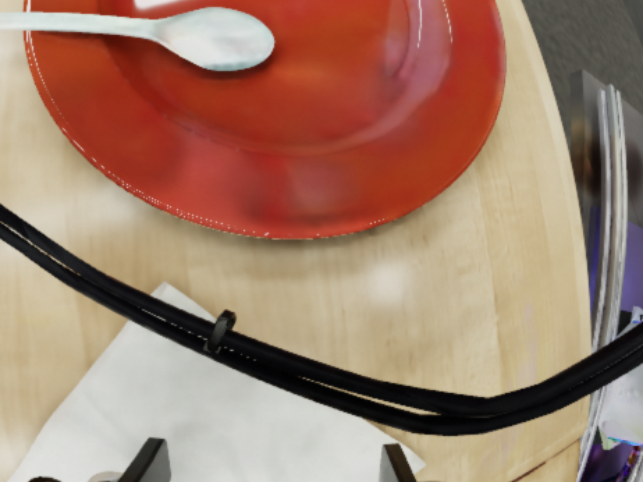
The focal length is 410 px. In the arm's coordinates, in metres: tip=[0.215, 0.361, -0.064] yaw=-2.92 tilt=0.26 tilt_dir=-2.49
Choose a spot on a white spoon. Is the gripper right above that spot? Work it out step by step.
White spoon: pixel (251, 38)
Going straight down, the gripper lands at: (268, 435)
Gap right in the picture ~ -0.010 m
Gap up in the picture ~ 0.187 m
Picture right, in the arm's axes = (cos(yaw), sin(yaw)) = (cos(-2.92), sin(-2.92)) = (-0.976, -0.220)
Picture up, in the arm's axes = (-sin(yaw), cos(yaw)) = (0.220, -0.976)
Move = gap right * picture right + gap up * picture up = -0.010 * (-0.976, -0.220) + 0.187 * (0.220, -0.976) = (0.051, -0.180) m
Goal = tip + move = (0.215, 0.361) + (0.051, -0.180) = (0.266, 0.181) m
Length of the move = sqrt(0.051**2 + (-0.180)**2) = 0.187 m
Lined up (within 0.02 m)? 0.187 >= 0.02, so no
